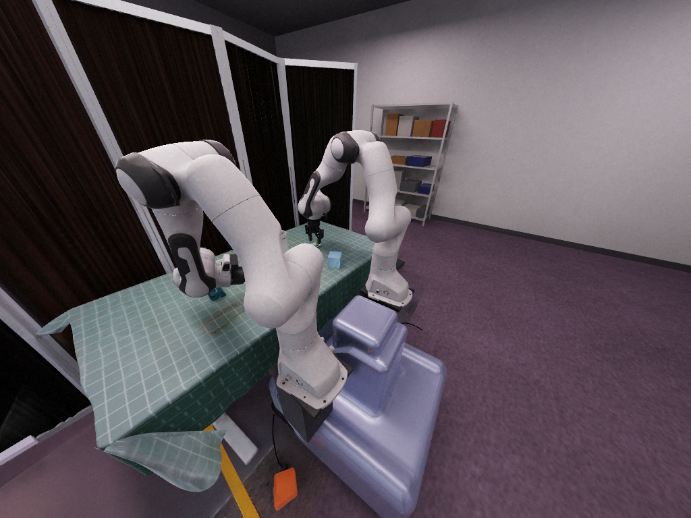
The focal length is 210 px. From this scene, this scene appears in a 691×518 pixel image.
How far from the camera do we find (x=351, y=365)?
814 mm

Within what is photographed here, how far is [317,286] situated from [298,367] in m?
0.231

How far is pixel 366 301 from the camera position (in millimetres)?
898

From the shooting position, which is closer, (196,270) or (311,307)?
(311,307)

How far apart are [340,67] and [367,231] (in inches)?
54.15

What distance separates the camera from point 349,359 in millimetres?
804

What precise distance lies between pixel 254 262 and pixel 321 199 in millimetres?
755

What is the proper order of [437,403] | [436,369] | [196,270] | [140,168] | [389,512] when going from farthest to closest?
[436,369], [437,403], [389,512], [196,270], [140,168]

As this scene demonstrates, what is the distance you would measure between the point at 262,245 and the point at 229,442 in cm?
122.3

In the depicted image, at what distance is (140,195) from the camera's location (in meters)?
0.380

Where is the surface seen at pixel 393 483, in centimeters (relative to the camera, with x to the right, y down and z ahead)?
(15.7, 74.1, 68.6)

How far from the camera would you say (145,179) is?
36.5 centimetres

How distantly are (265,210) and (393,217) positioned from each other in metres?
0.477

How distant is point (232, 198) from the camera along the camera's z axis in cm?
38.7

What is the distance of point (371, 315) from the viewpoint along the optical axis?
82.5cm

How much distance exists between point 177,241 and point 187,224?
0.168ft

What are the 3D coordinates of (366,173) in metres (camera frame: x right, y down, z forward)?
(0.076, -0.315, 0.769)

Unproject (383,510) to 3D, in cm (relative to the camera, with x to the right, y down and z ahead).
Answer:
(13.6, 89.7, 74.1)

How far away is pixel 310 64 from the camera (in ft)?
4.599

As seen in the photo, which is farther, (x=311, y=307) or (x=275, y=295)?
(x=311, y=307)

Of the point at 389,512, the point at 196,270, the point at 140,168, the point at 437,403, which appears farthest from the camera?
the point at 437,403

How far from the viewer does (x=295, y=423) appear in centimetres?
75.8

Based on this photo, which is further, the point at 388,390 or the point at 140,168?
the point at 388,390
